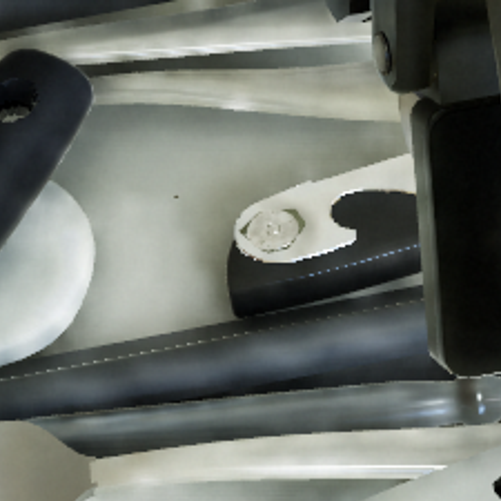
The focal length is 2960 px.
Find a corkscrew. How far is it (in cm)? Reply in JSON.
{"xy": [332, 250], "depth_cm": 54.1}
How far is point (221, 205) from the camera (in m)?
0.561
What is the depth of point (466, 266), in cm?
39.6
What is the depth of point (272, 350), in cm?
52.8
